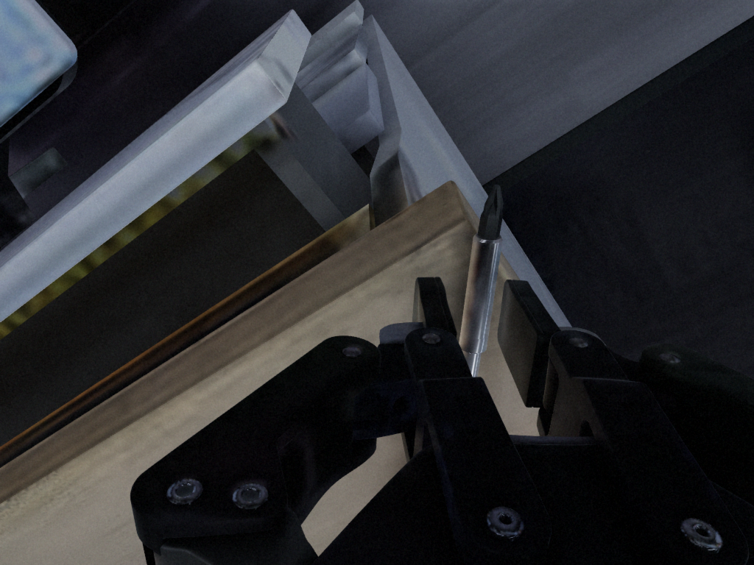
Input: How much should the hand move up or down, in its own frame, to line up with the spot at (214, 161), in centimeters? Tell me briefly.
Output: Move the gripper 2.8cm up.
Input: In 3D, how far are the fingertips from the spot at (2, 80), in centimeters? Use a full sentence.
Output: From the fingertips, the distance to the spot at (2, 80) comes to 25.7cm.
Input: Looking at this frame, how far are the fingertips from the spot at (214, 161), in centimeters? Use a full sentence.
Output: The distance separating the spot at (214, 161) from the fingertips is 13.8cm.
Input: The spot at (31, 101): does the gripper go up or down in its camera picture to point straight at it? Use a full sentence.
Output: Judging by the wrist camera, the tool tip reaches alignment with the spot at (31, 101) by moving up.
